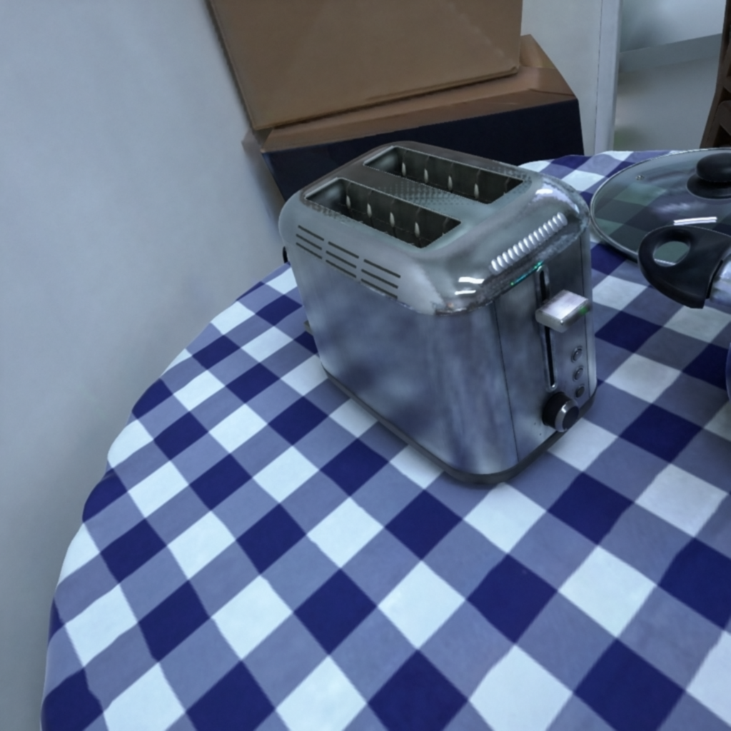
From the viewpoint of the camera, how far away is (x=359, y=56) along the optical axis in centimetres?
99.9

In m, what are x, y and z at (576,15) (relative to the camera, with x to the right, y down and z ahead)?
(0.459, -0.761, 1.232)

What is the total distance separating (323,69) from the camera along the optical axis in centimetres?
101.8

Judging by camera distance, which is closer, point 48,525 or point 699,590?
point 699,590

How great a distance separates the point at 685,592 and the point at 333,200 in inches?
14.27

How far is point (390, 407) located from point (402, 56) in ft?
2.60

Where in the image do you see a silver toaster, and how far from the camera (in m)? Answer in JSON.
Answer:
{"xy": [473, 261], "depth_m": 0.324}

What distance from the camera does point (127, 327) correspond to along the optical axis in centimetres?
72.8

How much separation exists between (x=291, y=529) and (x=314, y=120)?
886mm

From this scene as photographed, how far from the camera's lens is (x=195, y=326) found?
881 millimetres

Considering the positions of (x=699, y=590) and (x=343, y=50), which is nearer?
(x=699, y=590)

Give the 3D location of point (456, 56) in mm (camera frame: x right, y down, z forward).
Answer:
(159, -539, 987)

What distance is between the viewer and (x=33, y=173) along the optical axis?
1.962 ft

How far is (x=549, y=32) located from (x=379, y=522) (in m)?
1.26

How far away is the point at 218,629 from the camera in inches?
15.52

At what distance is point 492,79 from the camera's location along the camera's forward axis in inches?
40.07

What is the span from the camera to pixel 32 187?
0.60 meters

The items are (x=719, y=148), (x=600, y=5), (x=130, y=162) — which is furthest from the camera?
(x=600, y=5)
